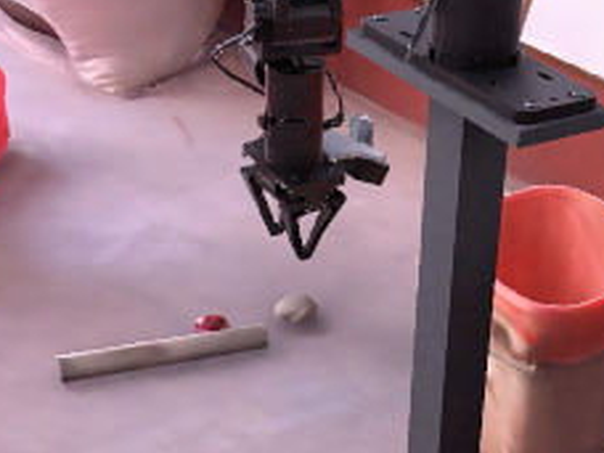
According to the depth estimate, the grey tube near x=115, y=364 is 144 cm from the camera.
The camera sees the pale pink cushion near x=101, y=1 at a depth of 212 cm.
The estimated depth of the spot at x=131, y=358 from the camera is 145 cm.
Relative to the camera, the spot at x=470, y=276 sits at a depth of 109 cm.
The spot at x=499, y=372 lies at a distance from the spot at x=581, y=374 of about 7 cm.
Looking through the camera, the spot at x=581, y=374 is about 125 cm away.
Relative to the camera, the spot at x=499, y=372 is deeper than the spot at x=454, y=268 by 18 cm.
